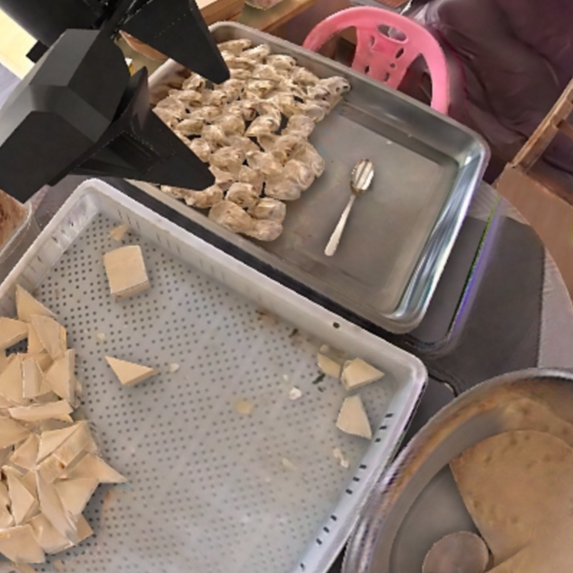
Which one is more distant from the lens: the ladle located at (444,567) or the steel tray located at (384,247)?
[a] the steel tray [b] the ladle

[a] the steel tray

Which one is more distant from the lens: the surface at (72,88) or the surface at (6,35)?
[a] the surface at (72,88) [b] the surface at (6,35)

[b] the surface at (6,35)

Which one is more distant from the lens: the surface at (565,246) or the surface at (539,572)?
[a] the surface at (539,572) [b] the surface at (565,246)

[b] the surface at (565,246)

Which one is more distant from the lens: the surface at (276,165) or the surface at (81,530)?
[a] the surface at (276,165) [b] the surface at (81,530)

[a] the surface at (276,165)

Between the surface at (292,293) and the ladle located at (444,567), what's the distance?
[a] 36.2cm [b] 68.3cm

[a] 36.2cm

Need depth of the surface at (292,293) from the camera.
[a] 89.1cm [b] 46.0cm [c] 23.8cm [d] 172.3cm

[b] 46.0cm

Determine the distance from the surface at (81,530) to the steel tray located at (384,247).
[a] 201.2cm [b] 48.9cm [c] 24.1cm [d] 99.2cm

[b] 48.9cm

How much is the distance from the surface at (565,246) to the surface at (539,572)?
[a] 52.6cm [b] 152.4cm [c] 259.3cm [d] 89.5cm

[d] 89.5cm

